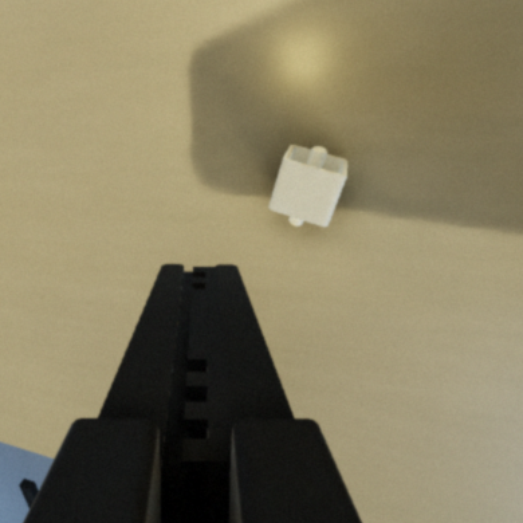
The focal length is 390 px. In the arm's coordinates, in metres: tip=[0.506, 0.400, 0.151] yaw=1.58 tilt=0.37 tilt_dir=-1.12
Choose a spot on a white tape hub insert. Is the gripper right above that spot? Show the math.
White tape hub insert: pixel (303, 195)
Going straight down, the gripper lands at: (274, 175)
Gap right in the image ≈ 0.011 m
Gap up in the image ≈ 0.002 m
Image right, in the arm's axes = (cos(yaw), sin(yaw)) = (cos(1.58), sin(1.58)) = (-0.009, 1.000)
Image up, in the arm's axes = (-sin(yaw), cos(yaw)) = (-1.000, -0.009)
Move = gap right * image right + gap up * image up = 0.011 * (-0.009, 1.000) + 0.002 * (-1.000, -0.009) = (-0.002, 0.011) m
Target = tip + move = (0.506, 0.400) + (-0.002, 0.011) = (0.504, 0.411) m
Length of the move = sqrt((-0.002)^2 + 0.011^2) = 0.011 m
Lined up (within 0.02 m)? 0.011 < 0.02, so yes
